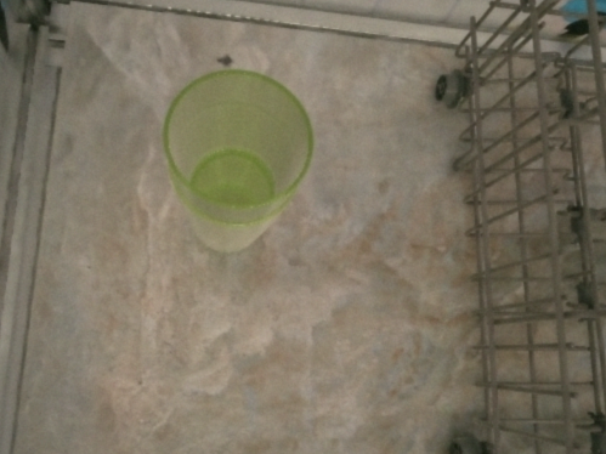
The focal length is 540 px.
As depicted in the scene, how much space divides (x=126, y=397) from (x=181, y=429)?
0.05 metres

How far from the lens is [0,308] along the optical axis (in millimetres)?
474

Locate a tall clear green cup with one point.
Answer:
(207, 227)

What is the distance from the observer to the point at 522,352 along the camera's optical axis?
19.33 inches

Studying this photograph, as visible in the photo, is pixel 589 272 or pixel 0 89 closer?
pixel 589 272

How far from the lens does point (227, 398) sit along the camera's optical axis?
17.17 inches

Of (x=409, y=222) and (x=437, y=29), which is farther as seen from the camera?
(x=437, y=29)

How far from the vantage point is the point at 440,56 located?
551mm

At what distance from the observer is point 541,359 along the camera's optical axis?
19.38 inches

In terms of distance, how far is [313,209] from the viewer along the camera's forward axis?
0.49m

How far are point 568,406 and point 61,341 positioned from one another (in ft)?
1.20

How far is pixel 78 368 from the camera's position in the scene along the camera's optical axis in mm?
422

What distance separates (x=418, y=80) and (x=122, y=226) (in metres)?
0.31

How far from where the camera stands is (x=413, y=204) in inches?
19.96

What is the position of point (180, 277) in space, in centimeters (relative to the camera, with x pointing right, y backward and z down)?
(-10.3, -45.3, 4.3)

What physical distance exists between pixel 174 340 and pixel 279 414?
0.11 m

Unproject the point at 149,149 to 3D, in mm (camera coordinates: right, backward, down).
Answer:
(-134, -475, -67)

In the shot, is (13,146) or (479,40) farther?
(479,40)
